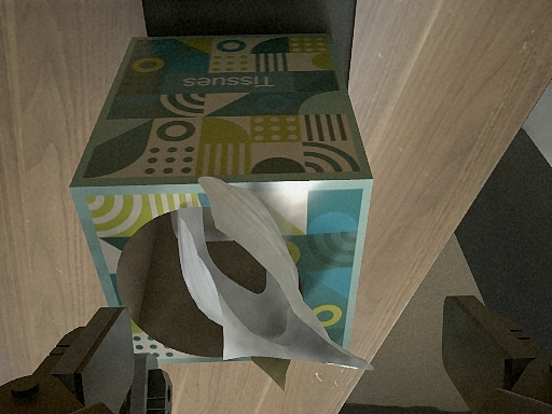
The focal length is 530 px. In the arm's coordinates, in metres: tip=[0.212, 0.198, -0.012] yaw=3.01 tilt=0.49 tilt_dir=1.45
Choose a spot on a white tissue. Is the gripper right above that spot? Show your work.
White tissue: at (278, 334)
Spot straight below the gripper: (285, 294)
Offset right in the picture: about -0.001 m
Offset up in the picture: about -0.085 m
Picture right, in the arm's axes = (cos(yaw), sin(yaw)) = (cos(3.01), sin(3.01)) = (-0.991, 0.131)
Picture up, in the arm's axes = (-sin(yaw), cos(yaw)) = (-0.131, -0.991)
Move = offset right * picture right + offset up * picture up = -0.001 * (-0.991, 0.131) + (-0.085) * (-0.131, -0.991) = (0.012, 0.084) m
New position = tip + move = (0.212, 0.198) + (0.012, 0.084) = (0.224, 0.282) m
Length of the move = sqrt(0.012^2 + 0.084^2) = 0.085 m
Lined up (within 0.02 m)? 0.085 >= 0.02, so no
